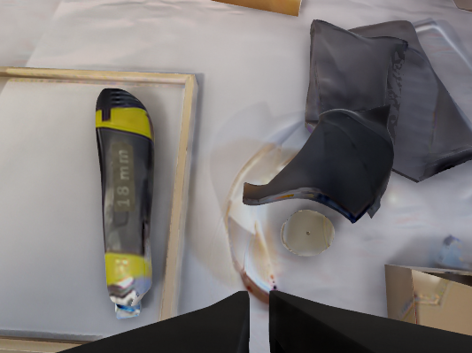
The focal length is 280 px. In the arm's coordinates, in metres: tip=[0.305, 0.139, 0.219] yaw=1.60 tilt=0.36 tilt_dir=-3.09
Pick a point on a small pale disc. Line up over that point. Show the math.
Small pale disc: pixel (298, 235)
Spot straight below the gripper: (249, 283)
Gap right in the image: about 0.034 m
Gap up in the image: about 0.031 m
Image right, in the arm's axes = (cos(yaw), sin(yaw)) = (cos(1.60), sin(1.60)) = (-0.029, 1.000)
Image up, in the arm's axes = (-sin(yaw), cos(yaw)) = (-1.000, -0.029)
Move = gap right * image right + gap up * image up = 0.034 * (-0.029, 1.000) + 0.031 * (-1.000, -0.029) = (-0.032, 0.033) m
Goal = tip + move = (0.305, 0.139) + (-0.032, 0.033) = (0.273, 0.172) m
Length of the move = sqrt((-0.032)^2 + 0.033^2) = 0.046 m
Lined up to begin with (within 0.02 m)? 0.046 >= 0.02, so no
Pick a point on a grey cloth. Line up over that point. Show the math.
Grey cloth: pixel (387, 108)
Spot straight below the gripper: (249, 283)
Gap right in the image: about 0.099 m
Gap up in the image: about 0.119 m
Image right, in the arm's axes = (cos(yaw), sin(yaw)) = (cos(1.60), sin(1.60)) = (-0.029, 1.000)
Image up, in the arm's axes = (-sin(yaw), cos(yaw)) = (-1.000, -0.029)
Move = gap right * image right + gap up * image up = 0.099 * (-0.029, 1.000) + 0.119 * (-1.000, -0.029) = (-0.122, 0.096) m
Goal = tip + move = (0.305, 0.139) + (-0.122, 0.096) = (0.183, 0.235) m
Length of the move = sqrt((-0.122)^2 + 0.096^2) = 0.155 m
Lined up to begin with (within 0.02 m)? 0.155 >= 0.02, so no
